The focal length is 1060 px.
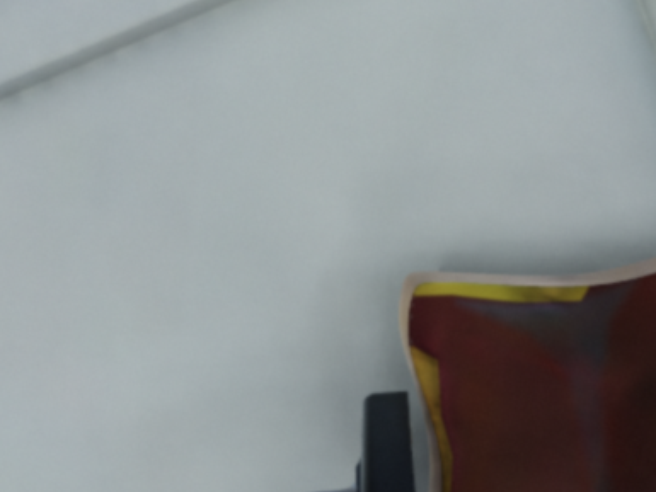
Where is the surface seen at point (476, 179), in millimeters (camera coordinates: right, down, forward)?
(24, -11, 172)

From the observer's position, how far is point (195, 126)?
17.2 cm

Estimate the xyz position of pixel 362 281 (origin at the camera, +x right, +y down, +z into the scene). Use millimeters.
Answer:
(6, 6, 175)

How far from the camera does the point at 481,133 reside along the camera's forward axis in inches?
6.74

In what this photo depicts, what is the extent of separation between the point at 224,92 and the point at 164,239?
26mm

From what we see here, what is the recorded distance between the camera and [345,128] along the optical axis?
0.562 ft

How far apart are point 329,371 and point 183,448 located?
0.028 metres

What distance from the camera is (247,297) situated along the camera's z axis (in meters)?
0.176

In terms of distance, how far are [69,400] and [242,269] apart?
3.6 cm

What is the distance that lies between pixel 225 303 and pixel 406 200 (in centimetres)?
3.4

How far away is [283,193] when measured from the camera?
173 mm

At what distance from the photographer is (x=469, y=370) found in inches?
6.19

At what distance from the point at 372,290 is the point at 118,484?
0.054 m

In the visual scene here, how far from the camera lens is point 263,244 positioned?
0.174 meters

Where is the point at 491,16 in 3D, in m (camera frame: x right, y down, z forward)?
(0.026, -0.037, 0.168)

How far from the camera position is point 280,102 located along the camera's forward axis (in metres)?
0.171

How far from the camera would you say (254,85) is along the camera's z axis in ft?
0.559
